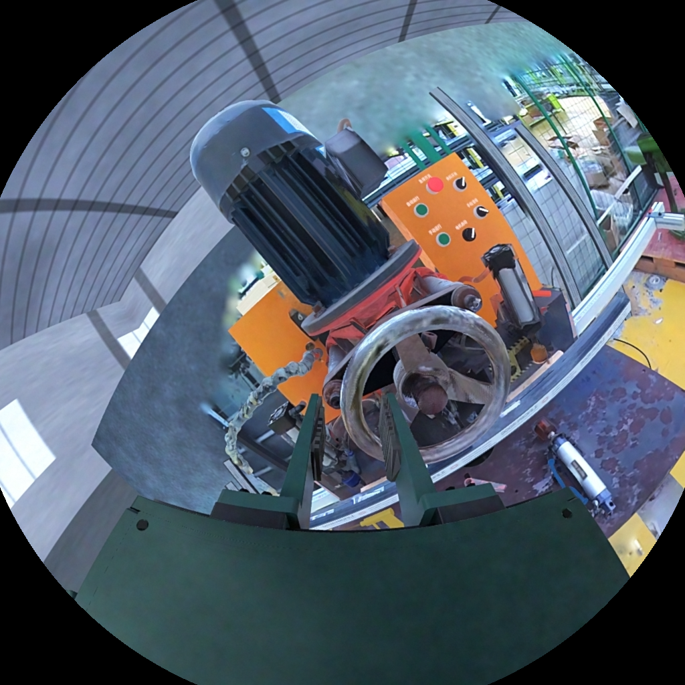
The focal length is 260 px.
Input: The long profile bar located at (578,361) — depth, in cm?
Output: about 36.4 centimetres
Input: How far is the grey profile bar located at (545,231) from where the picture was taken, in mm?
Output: about 895 millimetres
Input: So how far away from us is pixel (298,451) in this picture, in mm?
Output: about 98 millimetres
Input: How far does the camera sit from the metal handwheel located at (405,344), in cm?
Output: about 13.8 centimetres
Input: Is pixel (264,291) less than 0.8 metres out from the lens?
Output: yes
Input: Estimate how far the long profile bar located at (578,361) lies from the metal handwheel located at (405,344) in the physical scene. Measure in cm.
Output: about 49.9 centimetres
